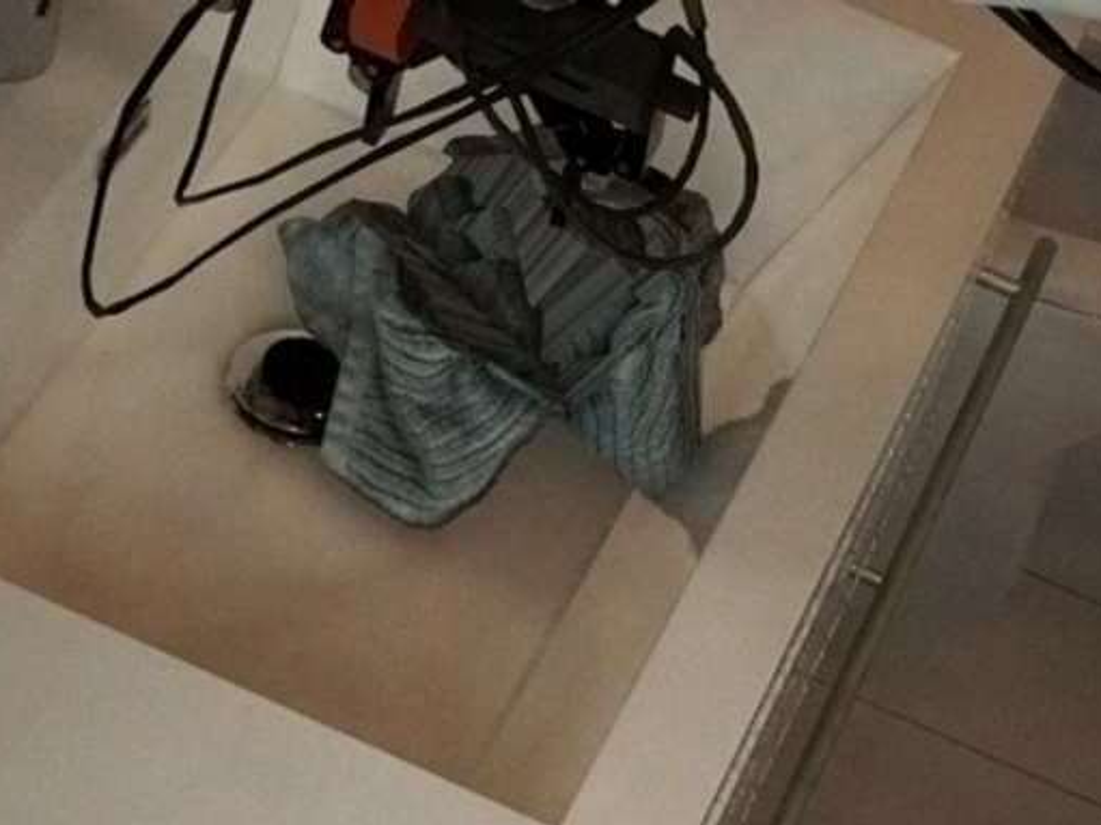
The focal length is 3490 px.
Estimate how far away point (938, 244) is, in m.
1.646
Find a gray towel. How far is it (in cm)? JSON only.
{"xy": [485, 300], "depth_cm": 162.6}
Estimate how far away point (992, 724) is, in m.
2.652
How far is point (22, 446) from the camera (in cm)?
160.4
